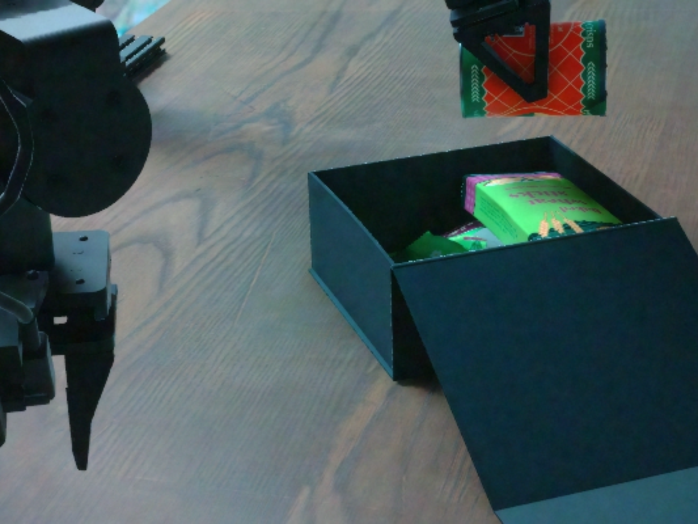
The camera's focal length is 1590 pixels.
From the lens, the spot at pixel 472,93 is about 111.4 centimetres away.
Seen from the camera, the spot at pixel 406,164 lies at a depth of 117.7 centimetres.
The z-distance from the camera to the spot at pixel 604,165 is 136.4 centimetres.
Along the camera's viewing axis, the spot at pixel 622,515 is 88.8 centimetres out.
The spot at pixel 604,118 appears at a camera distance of 146.9 centimetres.
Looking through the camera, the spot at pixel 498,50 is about 110.7 centimetres away.
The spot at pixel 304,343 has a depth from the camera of 108.3 centimetres.
